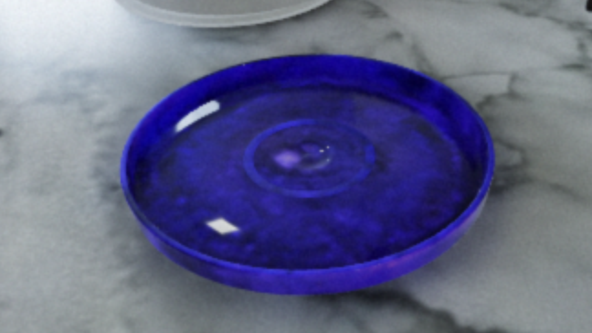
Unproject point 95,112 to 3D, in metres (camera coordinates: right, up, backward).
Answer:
(-0.054, 0.014, -0.194)

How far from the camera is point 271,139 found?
0.17 metres

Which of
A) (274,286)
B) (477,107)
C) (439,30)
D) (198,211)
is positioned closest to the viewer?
(274,286)

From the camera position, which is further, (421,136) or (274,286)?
(421,136)

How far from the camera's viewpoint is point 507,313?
0.13 meters

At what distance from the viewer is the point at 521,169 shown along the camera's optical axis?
0.540 feet

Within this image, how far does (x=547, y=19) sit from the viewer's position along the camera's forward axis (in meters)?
0.23

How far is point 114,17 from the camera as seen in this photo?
241 millimetres

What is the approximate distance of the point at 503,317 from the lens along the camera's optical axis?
0.13 metres

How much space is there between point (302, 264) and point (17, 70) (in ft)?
0.40

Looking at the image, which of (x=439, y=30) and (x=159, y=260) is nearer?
(x=159, y=260)

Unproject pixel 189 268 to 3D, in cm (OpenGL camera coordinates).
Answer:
(-2.1, -2.0, -14.0)

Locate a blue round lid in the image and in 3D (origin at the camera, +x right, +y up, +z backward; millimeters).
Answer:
[229, 160], at (-16, 1, -167)

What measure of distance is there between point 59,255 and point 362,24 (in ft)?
0.41

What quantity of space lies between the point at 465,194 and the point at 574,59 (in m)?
0.08

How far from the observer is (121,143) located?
18.2 cm

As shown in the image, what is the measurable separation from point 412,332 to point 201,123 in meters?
0.08

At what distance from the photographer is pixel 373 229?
0.479 ft
